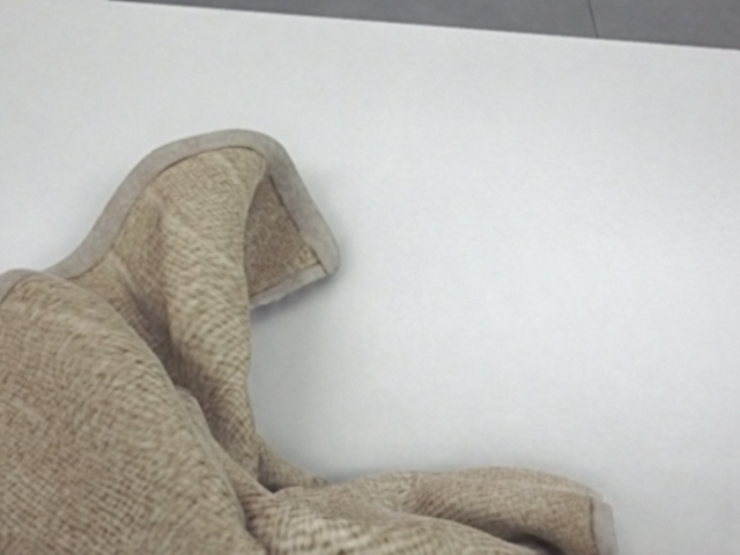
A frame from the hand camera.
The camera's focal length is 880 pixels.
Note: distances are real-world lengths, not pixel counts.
need distance the spot at [13, 328] to the spot at [408, 413]
Answer:
Between the spot at [13, 328] and the spot at [408, 413], the distance is 15.2 centimetres.
What distance separates the spot at [408, 413] from the camera?
Answer:
The estimated depth of the spot at [408, 413] from the camera is 35.3 centimetres.
Tell me how far it is between the spot at [74, 311] and the spot at [670, 461].
Answer:
The distance separating the spot at [74, 311] and the spot at [670, 461] is roughly 23.3 centimetres.
In this picture, how far from the camera is the spot at [670, 461]?
Answer:
The spot at [670, 461] appears at a camera distance of 35.0 centimetres.
whether the spot at [13, 328] is farther from the viewer than the spot at [685, 340]
Answer:
no
The spot at [416, 281] or the spot at [74, 311], farther from camera?
Answer:
When the spot at [416, 281] and the spot at [74, 311] are compared by camera distance, the farther is the spot at [416, 281].
